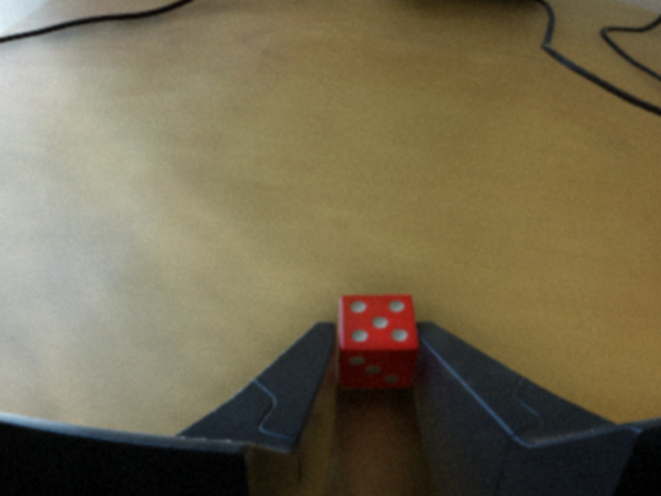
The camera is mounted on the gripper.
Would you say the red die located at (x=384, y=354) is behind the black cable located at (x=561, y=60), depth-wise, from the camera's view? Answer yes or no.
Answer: No
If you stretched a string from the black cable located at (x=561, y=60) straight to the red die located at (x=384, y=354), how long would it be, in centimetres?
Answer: That's roughly 15.4 cm.
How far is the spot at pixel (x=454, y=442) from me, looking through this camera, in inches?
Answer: Estimated at 3.0 in.
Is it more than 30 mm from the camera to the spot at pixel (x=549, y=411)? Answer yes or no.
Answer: Yes
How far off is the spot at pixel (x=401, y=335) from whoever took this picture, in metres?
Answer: Somewhere near 0.097 m.
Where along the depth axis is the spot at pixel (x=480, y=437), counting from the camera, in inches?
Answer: The spot at pixel (x=480, y=437) sits about 2.6 in away.
